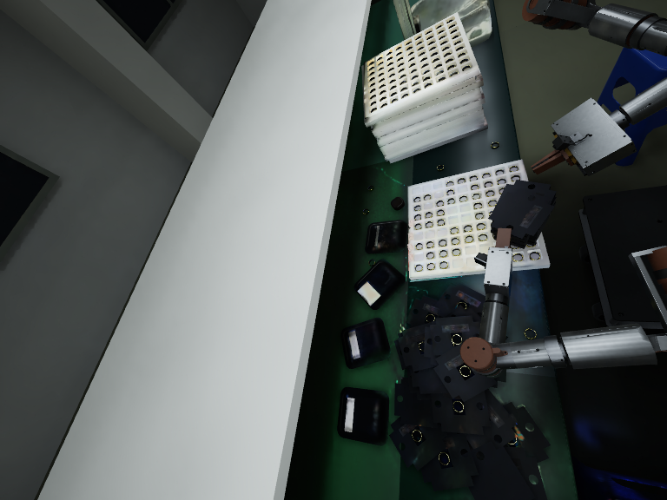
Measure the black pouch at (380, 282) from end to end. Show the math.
Physical size ≈ 13.9 cm
Edges: (363, 300), (395, 268)
Size in the image = sqrt((395 - 363)^2 + (300 - 268)^2) = 45 px
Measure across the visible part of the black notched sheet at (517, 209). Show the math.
Physical size ≈ 11.0 cm
Edges: (502, 198), (540, 226)
Size in the image = sqrt((540 - 502)^2 + (226 - 198)^2) = 47 px
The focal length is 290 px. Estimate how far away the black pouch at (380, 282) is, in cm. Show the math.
Depth = focal length * physical size / size in the image = 290 * 13.9 / 45 = 89.6 cm
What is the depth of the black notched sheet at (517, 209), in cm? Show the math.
Depth = focal length * physical size / size in the image = 290 * 11.0 / 47 = 67.9 cm
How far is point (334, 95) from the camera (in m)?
0.60
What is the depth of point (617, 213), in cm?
102.4
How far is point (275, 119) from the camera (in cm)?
67.7
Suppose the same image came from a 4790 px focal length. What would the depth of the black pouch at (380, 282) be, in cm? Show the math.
Depth = focal length * physical size / size in the image = 4790 * 13.9 / 45 = 1479.6 cm
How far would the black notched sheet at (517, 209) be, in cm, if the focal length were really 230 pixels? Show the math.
Depth = focal length * physical size / size in the image = 230 * 11.0 / 47 = 53.8 cm
